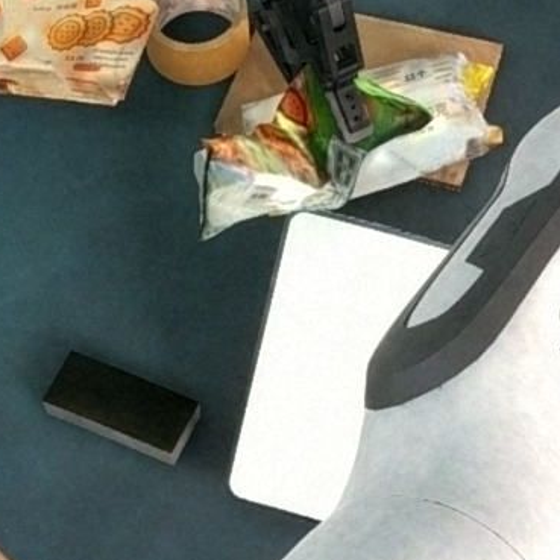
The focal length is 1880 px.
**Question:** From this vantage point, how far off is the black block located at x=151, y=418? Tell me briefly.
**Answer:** 1.43 meters.

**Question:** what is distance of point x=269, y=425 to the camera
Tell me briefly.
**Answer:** Around 1.37 meters.

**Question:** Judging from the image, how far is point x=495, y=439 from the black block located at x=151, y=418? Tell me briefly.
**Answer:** I'd say 0.80 meters.

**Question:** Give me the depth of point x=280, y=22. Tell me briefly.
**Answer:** 1.24 meters, roughly.

